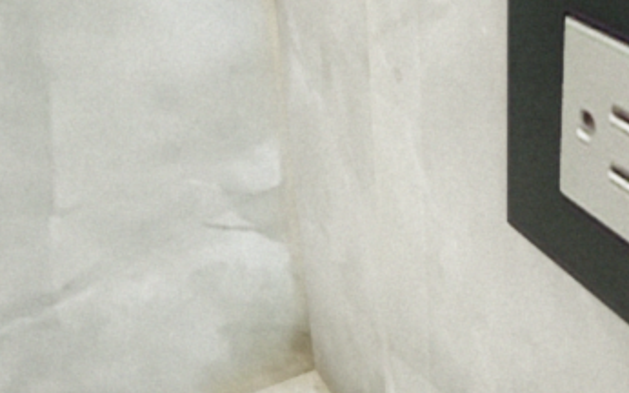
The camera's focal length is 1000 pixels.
Can you tell if the spot at 282,392 is closer to the camera than the spot at 591,75? Answer: Nope
Distance of the spot at 555,51 from the lens? Reply in plain English. Answer: The spot at 555,51 sits about 20.2 centimeters away.
Could you figure out which of the spot at 286,386 and the spot at 589,188 is farther away? Reply in plain English. Answer: That's the spot at 286,386.
I want to know how far the spot at 560,142 is from the camera. Reply in plain English. Answer: The camera is 21.0 centimeters from the spot at 560,142.
Quick one: depth of the spot at 539,150? Reply in plain English. Answer: Somewhere near 21.9 centimeters.
How far are the spot at 560,142 and the spot at 286,386 from each other? Reply in plain English. Answer: Roughly 30.3 centimeters.
